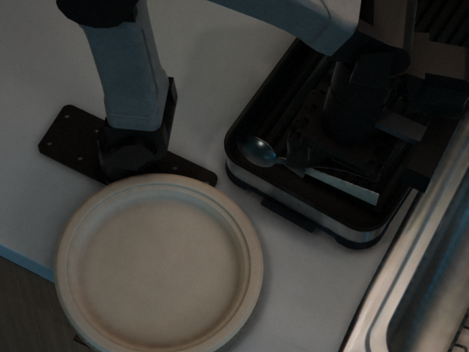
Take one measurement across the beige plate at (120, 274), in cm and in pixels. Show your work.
Physical size ≈ 22.3 cm
Opposite edges: (53, 270), (263, 270)
Size in pixels = 263 − 53 = 210 px
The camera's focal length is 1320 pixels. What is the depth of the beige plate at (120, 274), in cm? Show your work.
Distance = focal length × physical size / size in pixels = 1320 × 22.3 / 210 = 140.2 cm
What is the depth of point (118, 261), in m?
1.42
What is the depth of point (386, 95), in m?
1.23
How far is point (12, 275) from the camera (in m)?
1.59
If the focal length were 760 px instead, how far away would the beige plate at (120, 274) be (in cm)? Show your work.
Distance = focal length × physical size / size in pixels = 760 × 22.3 / 210 = 80.7 cm
